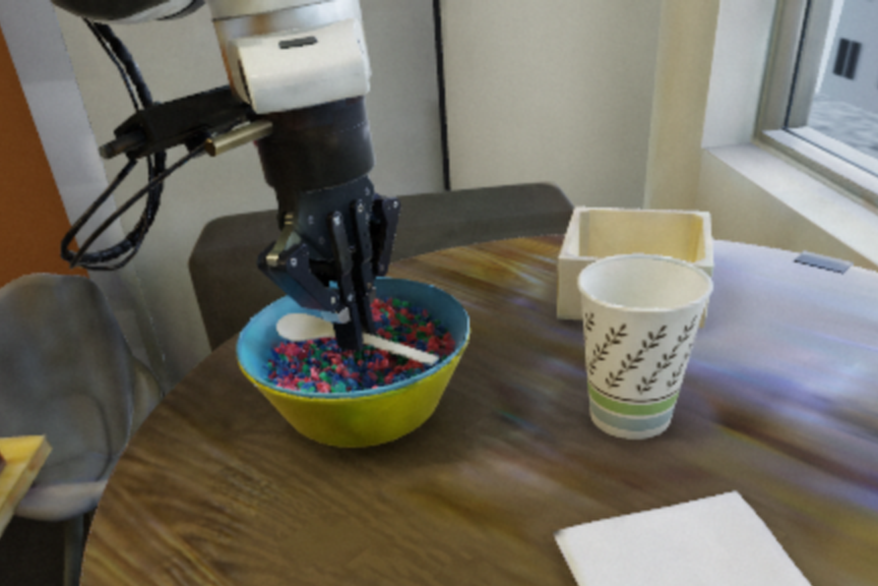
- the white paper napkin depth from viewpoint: 430mm
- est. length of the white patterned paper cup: 132mm
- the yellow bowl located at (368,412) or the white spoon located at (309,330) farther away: the white spoon
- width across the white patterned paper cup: 71mm
